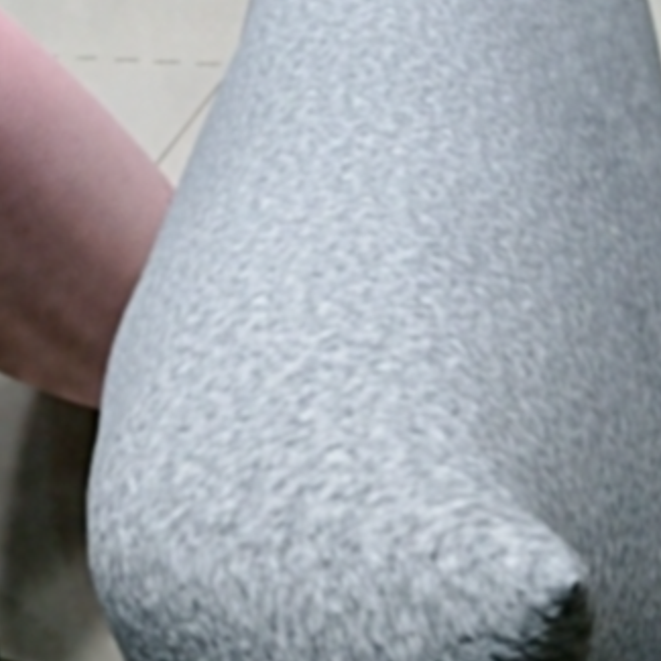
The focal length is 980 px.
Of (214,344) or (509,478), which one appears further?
(214,344)

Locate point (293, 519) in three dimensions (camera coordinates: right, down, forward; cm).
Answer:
(-0.2, 1.3, 6.7)

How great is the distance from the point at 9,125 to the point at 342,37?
276 millimetres

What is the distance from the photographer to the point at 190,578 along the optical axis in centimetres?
7.4

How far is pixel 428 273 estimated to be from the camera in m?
0.099

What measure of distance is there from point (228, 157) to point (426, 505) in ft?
0.307

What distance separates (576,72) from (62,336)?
0.361 metres

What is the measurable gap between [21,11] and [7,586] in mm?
790

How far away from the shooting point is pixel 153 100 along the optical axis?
95.3cm

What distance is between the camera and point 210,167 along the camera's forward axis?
151 millimetres

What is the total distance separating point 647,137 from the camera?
185 mm

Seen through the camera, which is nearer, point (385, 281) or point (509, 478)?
point (509, 478)

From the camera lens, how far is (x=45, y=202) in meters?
0.416

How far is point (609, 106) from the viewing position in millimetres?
173

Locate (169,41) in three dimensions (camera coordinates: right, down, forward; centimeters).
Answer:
(-17.0, -30.7, 103.3)

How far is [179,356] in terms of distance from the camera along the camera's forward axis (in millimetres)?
101

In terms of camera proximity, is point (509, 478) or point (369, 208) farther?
point (369, 208)
